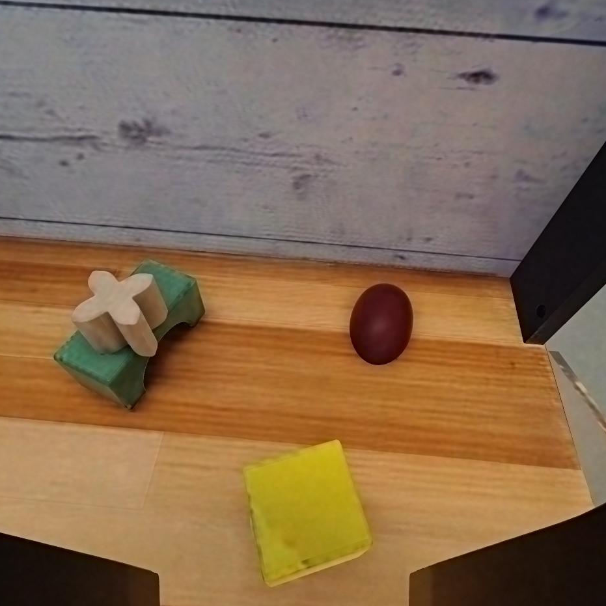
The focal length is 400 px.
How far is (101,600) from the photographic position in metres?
0.061

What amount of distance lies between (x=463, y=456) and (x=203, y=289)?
6.02 inches

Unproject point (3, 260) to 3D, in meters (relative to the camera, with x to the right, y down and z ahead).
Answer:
(-0.172, -0.024, 0.231)

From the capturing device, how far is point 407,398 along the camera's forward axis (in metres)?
0.188

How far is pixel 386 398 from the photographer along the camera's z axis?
187 millimetres

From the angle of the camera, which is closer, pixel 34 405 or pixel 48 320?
pixel 34 405

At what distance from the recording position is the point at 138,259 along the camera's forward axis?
0.234 metres

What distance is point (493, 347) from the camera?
0.673 ft

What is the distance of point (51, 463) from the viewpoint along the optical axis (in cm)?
16.7

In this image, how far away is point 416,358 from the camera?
0.200m

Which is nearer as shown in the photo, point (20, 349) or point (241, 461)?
point (241, 461)

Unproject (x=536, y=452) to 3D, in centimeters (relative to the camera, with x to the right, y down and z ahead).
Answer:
(10.2, 6.6, 17.4)

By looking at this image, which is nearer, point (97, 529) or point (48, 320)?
point (97, 529)

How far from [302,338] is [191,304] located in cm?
5.8

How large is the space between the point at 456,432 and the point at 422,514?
3.9 centimetres

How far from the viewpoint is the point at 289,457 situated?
0.373 feet

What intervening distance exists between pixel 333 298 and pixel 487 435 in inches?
3.93
